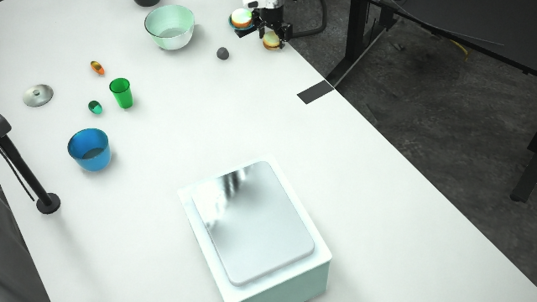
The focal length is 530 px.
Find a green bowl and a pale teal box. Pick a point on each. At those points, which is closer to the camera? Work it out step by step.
Green bowl: pixel (163, 23), depth ~ 178.8 cm
Pale teal box: pixel (242, 226), depth ~ 112.7 cm
Compare the depths: 112.7 < 178.8
Answer: pale teal box
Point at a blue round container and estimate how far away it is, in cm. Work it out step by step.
Location: (91, 153)
Edges: (77, 132), (106, 166)
Size in pixels = sqrt((106 - 77)**2 + (166 - 132)**2) = 45 px
Real size ~ 12.1 cm
Distance from the camera = focal length * real size / size in pixels = 530 * 12.1 / 45 = 142.5 cm
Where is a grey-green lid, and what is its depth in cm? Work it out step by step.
Location: (46, 92)
Edges: (23, 100), (52, 90)
Size in pixels = sqrt((52 - 23)**2 + (100 - 90)**2) = 31 px
Real size ~ 8.9 cm
Distance from the camera = focal length * real size / size in pixels = 530 * 8.9 / 31 = 152.2 cm
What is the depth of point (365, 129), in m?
1.540
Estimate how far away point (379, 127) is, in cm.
253.5
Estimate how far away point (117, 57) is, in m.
1.738
